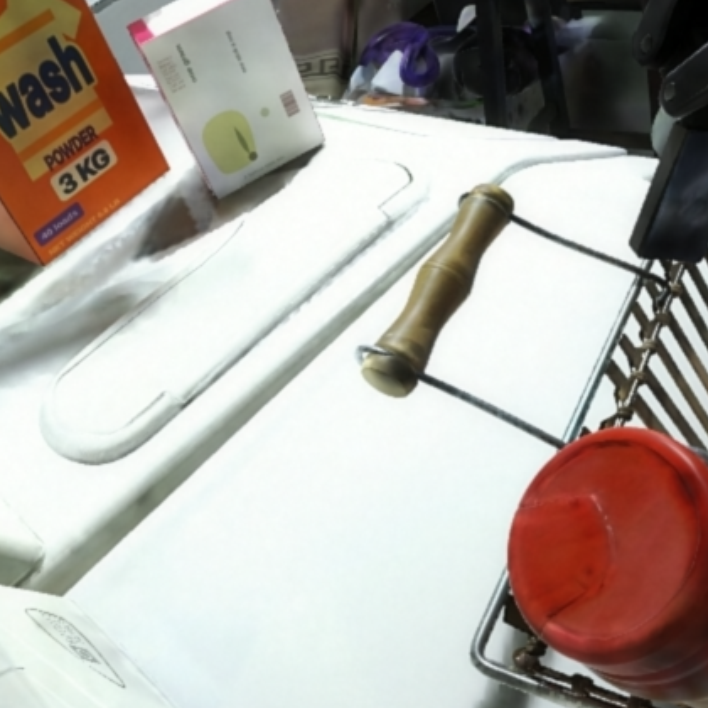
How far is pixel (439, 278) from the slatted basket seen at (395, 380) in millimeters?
48 millimeters
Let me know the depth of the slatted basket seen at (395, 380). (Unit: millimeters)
290 millimeters
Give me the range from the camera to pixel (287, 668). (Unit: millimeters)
379 millimeters
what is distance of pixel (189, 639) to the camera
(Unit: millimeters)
404 millimeters
